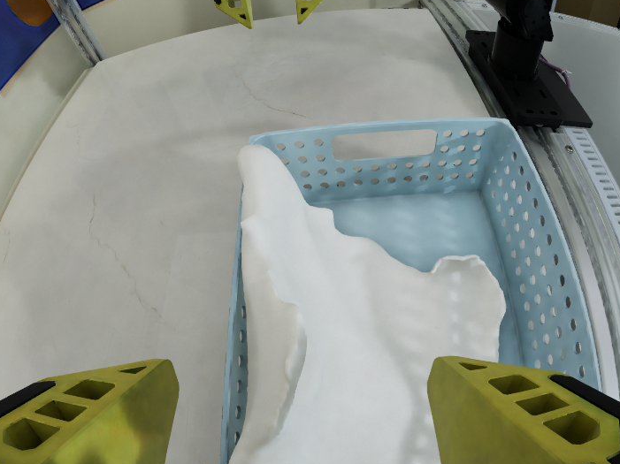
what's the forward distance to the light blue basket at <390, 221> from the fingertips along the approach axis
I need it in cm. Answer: Approximately 20.5 cm.
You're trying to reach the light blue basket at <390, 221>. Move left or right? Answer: right
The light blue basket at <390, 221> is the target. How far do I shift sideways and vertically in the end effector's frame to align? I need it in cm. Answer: Shift 8.0 cm to the right and 2.2 cm down.
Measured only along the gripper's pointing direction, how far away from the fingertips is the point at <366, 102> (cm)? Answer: 34.3 cm from the fingertips.
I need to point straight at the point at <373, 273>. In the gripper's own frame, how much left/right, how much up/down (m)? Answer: To center the point at <373, 273> on the tool axis, the gripper moves 0.053 m to the right and 0.040 m down.
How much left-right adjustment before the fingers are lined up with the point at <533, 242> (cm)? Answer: Something like 16.8 cm to the right.
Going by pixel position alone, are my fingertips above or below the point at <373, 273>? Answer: The fingertips appear below the point at <373, 273> in the image.
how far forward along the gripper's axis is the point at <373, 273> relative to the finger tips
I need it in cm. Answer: I'd say 14.1 cm.
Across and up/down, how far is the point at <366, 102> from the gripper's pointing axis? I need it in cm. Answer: To center the point at <366, 102> on the tool axis, the gripper moves 7.9 cm to the right and 8.2 cm up.
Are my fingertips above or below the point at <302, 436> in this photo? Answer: The fingertips appear above the point at <302, 436> in the photo.
